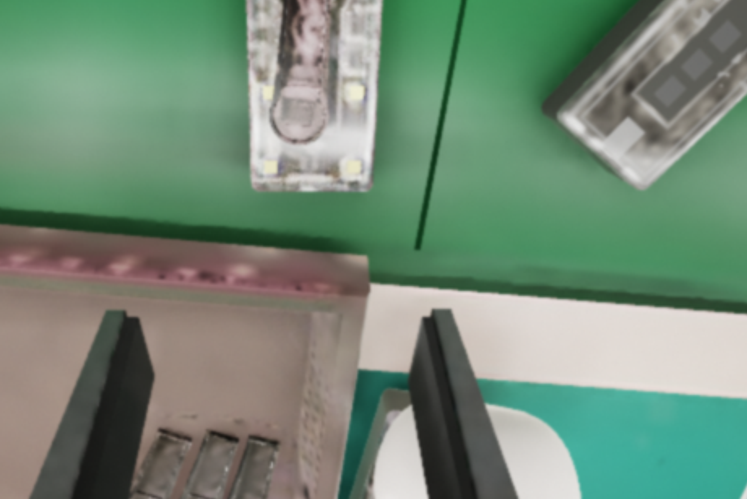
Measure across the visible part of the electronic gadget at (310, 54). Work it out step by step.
Real span ≈ 4.3 cm
Edges: (248, 54), (379, 54)
Apparent span = 379 - 248 = 131 px
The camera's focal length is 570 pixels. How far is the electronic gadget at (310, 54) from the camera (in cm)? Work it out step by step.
Depth = focal length × real span / apparent span = 570 × 4.3 / 131 = 18.7 cm
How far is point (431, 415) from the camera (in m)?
0.113
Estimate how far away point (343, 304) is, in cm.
20.2
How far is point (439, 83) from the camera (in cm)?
21.1
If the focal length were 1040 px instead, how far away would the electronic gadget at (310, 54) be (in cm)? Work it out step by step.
Depth = focal length × real span / apparent span = 1040 × 4.3 / 131 = 34.1 cm
